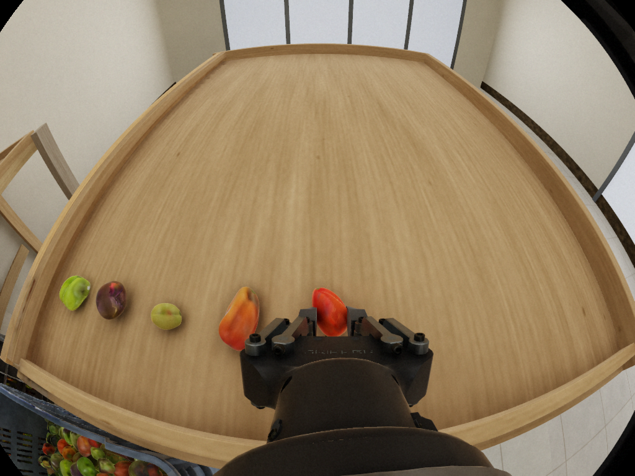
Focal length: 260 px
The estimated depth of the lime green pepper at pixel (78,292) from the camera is 227 millimetres.
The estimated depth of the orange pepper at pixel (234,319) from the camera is 209 millimetres.
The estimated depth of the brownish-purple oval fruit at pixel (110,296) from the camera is 210 millimetres.
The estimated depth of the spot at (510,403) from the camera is 172 millimetres.
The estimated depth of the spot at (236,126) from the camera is 476 millimetres.
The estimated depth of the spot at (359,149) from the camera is 414 millimetres.
